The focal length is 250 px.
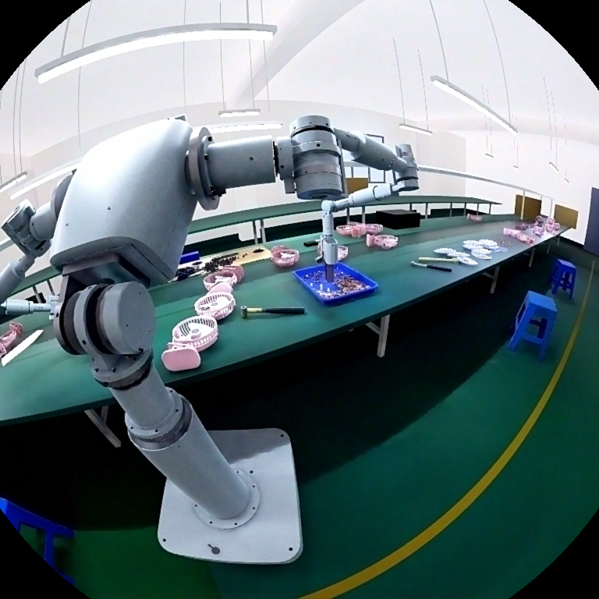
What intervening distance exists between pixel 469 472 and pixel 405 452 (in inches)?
15.31

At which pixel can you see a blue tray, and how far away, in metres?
[366, 281], 1.106 metres

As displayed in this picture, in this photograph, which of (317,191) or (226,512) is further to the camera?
(226,512)

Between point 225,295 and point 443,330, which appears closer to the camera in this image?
point 225,295

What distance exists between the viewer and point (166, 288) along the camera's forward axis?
1.286 meters

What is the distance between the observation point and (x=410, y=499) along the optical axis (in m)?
0.830

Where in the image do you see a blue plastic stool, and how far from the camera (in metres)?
(536, 308), 1.355 metres

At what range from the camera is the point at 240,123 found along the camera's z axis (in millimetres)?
1320

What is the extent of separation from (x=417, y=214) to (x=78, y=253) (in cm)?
251.0

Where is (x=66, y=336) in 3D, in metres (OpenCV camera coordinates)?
(-0.363, 0.058, 0.270)

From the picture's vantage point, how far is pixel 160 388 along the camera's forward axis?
1.285 feet

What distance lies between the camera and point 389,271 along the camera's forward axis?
49.56 inches

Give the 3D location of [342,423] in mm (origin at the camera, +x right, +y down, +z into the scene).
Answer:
(242, 709, 1300)

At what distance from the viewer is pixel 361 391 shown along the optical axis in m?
1.507

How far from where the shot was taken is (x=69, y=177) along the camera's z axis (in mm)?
345

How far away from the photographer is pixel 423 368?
160.6cm

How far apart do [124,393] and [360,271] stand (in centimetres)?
117.4

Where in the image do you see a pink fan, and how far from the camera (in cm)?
(220, 297), 99.0 cm

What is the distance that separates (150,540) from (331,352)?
5.659 ft

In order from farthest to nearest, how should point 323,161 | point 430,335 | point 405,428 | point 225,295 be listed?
point 430,335, point 405,428, point 225,295, point 323,161
